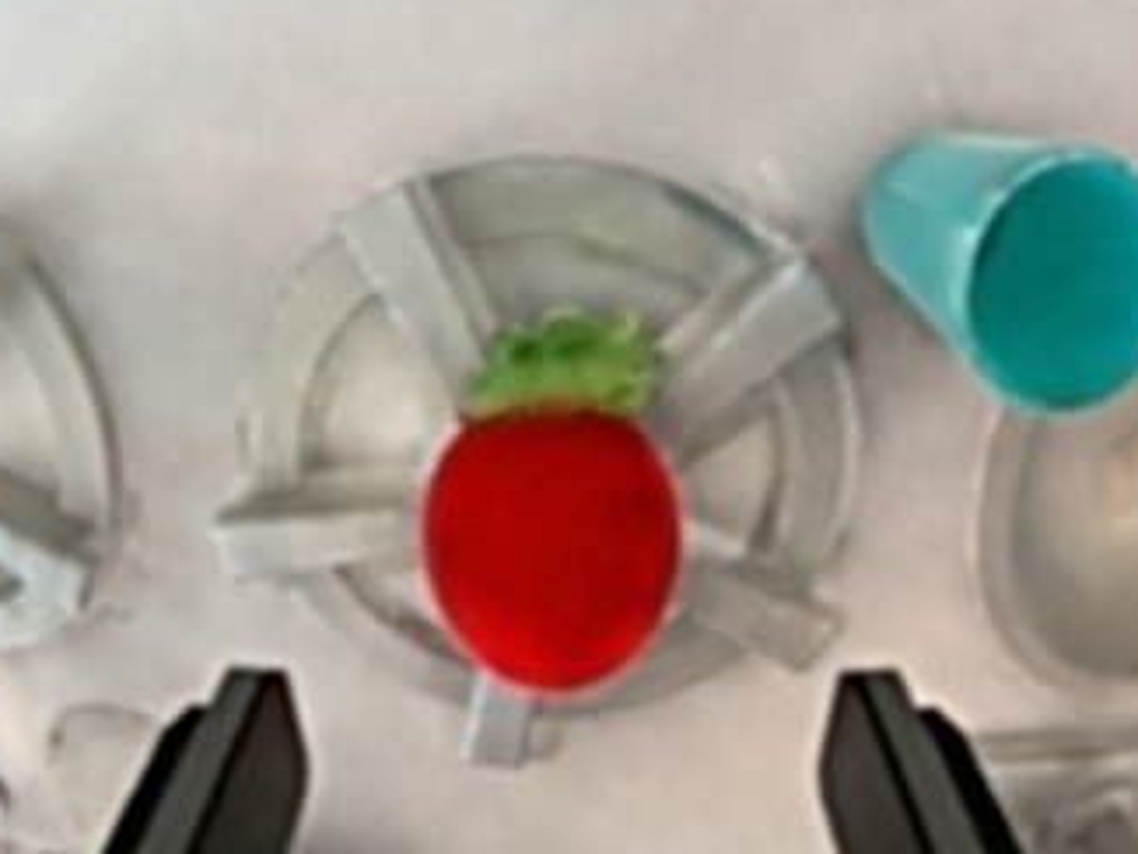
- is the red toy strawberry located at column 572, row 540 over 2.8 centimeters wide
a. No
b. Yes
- b. Yes
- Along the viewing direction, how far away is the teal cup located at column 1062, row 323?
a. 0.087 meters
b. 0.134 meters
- b. 0.134 meters
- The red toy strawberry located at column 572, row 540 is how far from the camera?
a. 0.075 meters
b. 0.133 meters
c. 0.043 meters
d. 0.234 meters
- b. 0.133 meters
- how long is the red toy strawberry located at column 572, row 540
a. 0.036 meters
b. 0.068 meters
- b. 0.068 meters
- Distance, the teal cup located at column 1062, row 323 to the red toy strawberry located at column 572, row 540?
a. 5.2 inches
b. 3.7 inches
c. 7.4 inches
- b. 3.7 inches
